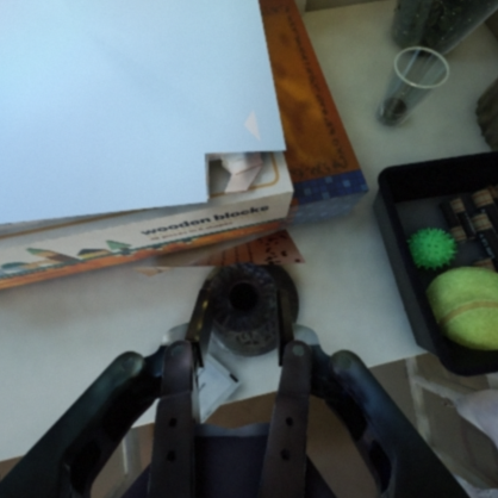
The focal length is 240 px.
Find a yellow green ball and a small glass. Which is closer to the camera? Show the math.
Yellow green ball: at (483, 300), depth ≈ 17.1 cm
Small glass: at (408, 73), depth ≈ 26.3 cm
Compare the depths: 17.1 < 26.3
Closer: yellow green ball
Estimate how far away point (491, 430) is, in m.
0.319
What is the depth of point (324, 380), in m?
0.101
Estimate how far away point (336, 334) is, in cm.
22.3
